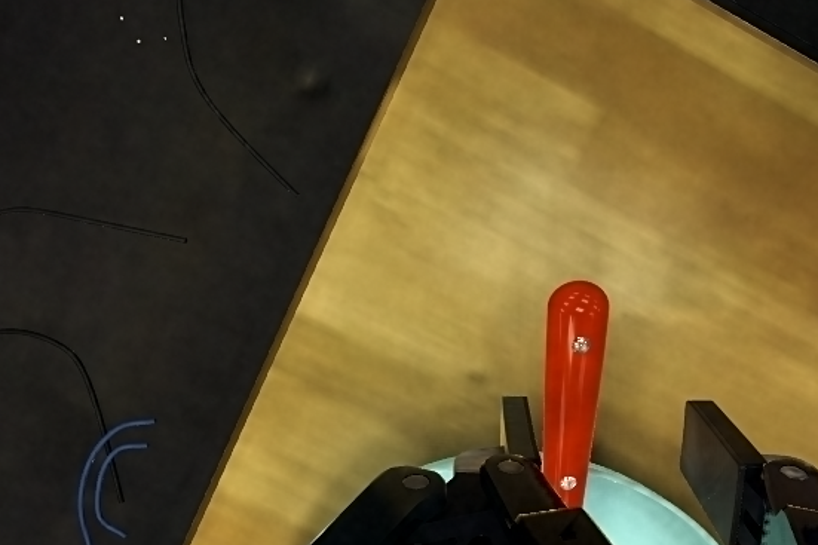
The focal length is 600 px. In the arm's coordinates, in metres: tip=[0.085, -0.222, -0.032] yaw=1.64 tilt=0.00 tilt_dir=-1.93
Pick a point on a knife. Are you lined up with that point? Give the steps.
Knife: at (576, 416)
Spot straight below the gripper: (592, 406)
Gap right in the image: about -0.004 m
Gap up in the image: about -0.003 m
Image right, in the arm's axes = (cos(yaw), sin(yaw)) = (cos(1.64), sin(1.64)) = (-0.069, 0.998)
Image up, in the arm's axes = (-sin(yaw), cos(yaw)) = (-0.998, -0.069)
Move = gap right * image right + gap up * image up = -0.004 * (-0.069, 0.998) + (-0.003) * (-0.998, -0.069) = (0.003, -0.004) m
New position = tip + move = (0.085, -0.222) + (0.003, -0.004) = (0.088, -0.226) m
Length of the move = sqrt(0.003^2 + (-0.004)^2) = 0.005 m
Lined up (within 0.02 m)? 0.005 < 0.02, so yes
